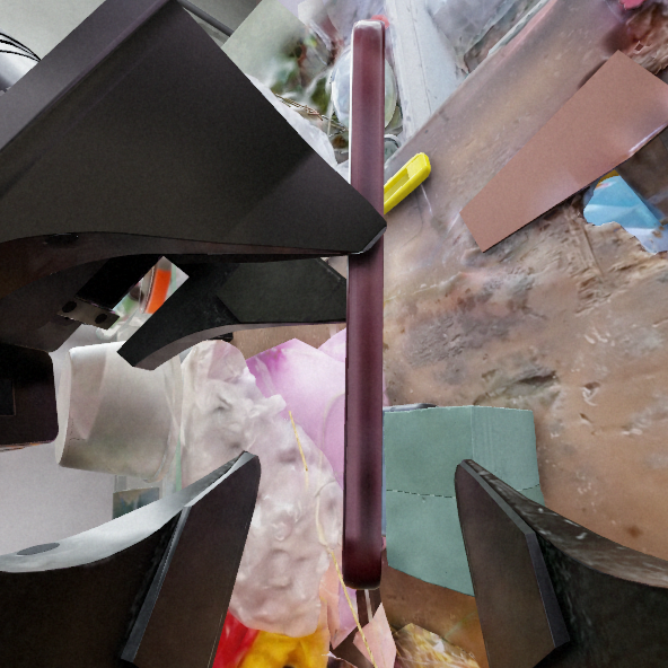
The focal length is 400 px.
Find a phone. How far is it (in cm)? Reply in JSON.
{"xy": [368, 536], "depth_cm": 10.7}
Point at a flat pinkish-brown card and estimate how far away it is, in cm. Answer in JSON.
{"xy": [542, 176], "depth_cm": 30.1}
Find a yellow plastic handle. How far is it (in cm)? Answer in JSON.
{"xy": [420, 173], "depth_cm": 38.4}
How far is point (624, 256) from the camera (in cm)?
25.9
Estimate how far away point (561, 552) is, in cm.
7.4
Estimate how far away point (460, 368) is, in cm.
34.5
